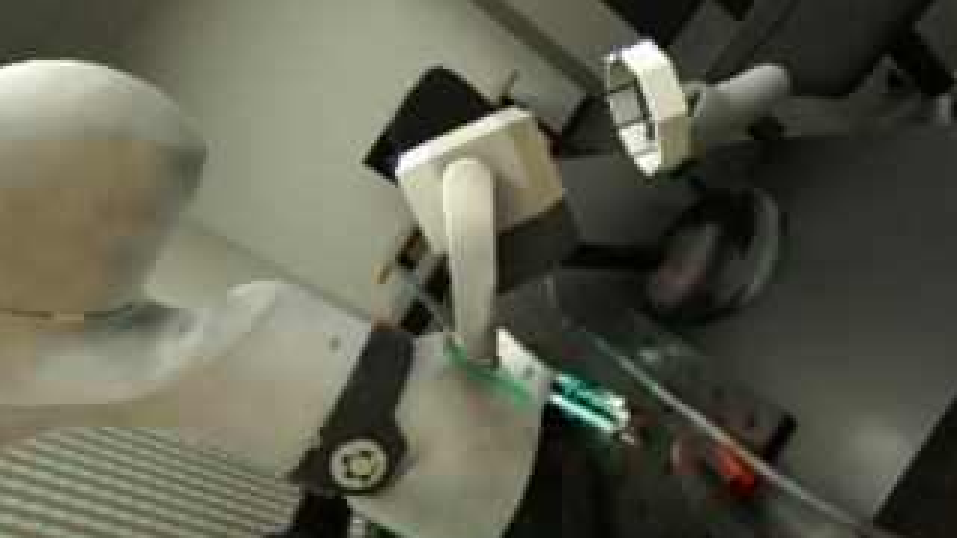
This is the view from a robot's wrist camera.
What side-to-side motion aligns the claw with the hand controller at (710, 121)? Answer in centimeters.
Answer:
Right by 12.1 cm
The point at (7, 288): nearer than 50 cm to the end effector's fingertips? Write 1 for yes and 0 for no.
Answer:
1
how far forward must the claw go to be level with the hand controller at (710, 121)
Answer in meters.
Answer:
Around 0.195 m
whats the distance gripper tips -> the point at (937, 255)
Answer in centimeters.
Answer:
Around 22.4 cm
